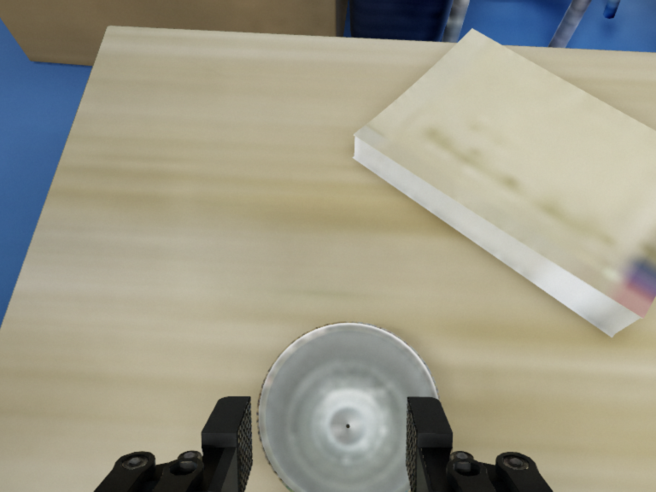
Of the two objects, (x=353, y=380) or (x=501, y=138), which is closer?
(x=353, y=380)

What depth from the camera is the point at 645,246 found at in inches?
11.72

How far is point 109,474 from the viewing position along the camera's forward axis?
102mm

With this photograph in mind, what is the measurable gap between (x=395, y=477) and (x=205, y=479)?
167 mm

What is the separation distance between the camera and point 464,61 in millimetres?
366

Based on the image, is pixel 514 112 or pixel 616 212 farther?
pixel 514 112

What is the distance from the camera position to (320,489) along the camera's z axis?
9.86 inches

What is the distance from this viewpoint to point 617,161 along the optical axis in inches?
12.91

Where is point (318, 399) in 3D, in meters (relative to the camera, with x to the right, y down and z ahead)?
(-0.005, 0.079, 0.279)

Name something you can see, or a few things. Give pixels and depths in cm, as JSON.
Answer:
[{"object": "cream book", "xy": [455, 139], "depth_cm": 33.5}]

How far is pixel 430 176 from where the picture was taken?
31.7 centimetres

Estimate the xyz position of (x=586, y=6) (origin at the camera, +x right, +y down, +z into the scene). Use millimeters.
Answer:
(568, -526, 1172)

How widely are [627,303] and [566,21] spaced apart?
1151mm

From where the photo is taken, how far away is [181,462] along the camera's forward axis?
0.348 feet

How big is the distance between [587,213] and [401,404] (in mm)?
154

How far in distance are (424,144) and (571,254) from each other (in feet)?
0.351

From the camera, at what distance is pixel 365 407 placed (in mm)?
279

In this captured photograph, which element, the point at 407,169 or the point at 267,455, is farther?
the point at 407,169
